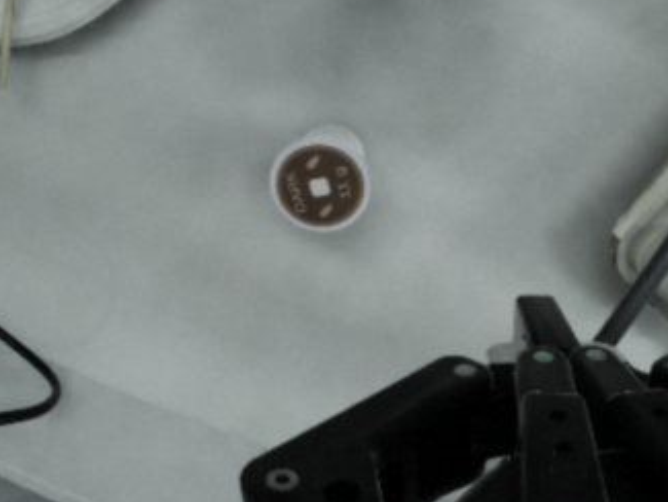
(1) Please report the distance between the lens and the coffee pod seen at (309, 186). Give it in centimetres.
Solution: I'd estimate 27.3 centimetres.
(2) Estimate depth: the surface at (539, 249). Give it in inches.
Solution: The surface at (539, 249) sits about 12.8 inches away.
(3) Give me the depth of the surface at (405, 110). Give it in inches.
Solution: It's roughly 11.6 inches from the lens.
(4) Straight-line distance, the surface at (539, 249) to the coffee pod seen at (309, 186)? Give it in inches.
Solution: Around 5.8 inches, point to point.
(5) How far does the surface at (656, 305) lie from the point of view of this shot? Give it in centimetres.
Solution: 28.0 centimetres from the camera.
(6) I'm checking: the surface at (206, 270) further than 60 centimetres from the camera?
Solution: No.
